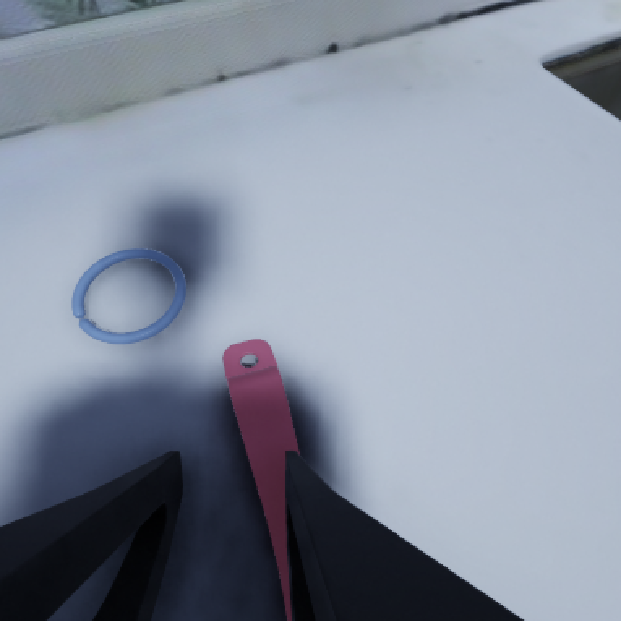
For the spot at [167, 167] and the spot at [584, 471], which is farther from the camera?
spot at [167, 167]
Work out how far the blue plastic ring at [156, 329] is from the camera's viewpoint. Report lengths in inches.
4.8
Give me the range from the camera to the spot at [205, 516]. Report lengths in inches.
3.7
distance from camera to the spot at [367, 18]? Report lengths in inches.
9.4
The spot at [101, 495] is how far from the camera? Report lengths in inches.
2.2
